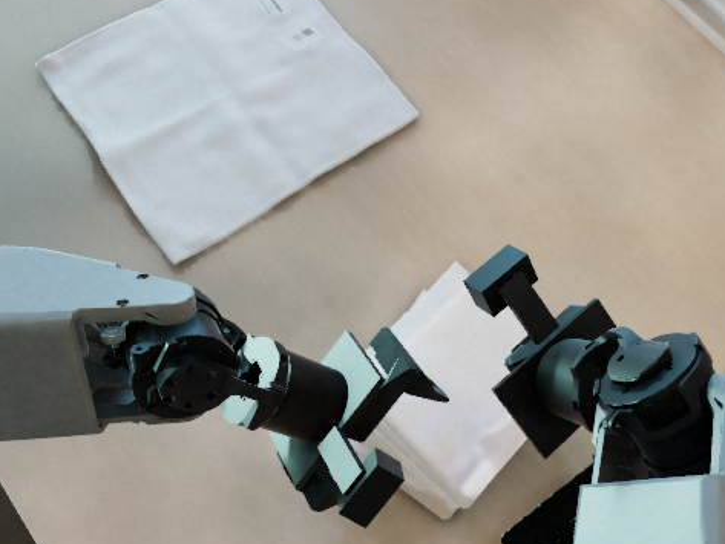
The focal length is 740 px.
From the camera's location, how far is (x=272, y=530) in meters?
0.67

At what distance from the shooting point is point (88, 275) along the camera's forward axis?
489 mm

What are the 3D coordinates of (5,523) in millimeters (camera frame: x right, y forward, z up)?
(-612, 1433, -448)

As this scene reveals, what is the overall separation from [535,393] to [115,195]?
0.52m

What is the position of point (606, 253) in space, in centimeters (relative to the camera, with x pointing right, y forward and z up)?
(26.2, 75.2, 2.0)

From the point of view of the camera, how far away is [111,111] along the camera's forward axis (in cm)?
86.6

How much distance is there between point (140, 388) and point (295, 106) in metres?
0.47

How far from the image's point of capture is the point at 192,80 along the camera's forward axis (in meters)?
0.88

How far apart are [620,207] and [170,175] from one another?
48.0 cm

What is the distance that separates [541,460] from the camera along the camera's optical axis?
0.67 metres

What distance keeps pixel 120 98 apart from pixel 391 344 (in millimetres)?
478

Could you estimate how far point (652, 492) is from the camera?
0.34 metres

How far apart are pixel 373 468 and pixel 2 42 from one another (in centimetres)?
70.5

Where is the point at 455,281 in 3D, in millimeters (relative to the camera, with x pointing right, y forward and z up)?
(91, 688, -9)

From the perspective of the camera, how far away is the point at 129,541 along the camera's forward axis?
0.68 meters

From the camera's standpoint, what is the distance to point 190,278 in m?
0.78

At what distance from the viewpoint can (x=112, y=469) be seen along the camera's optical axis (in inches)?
27.70

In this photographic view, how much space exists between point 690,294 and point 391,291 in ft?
1.03
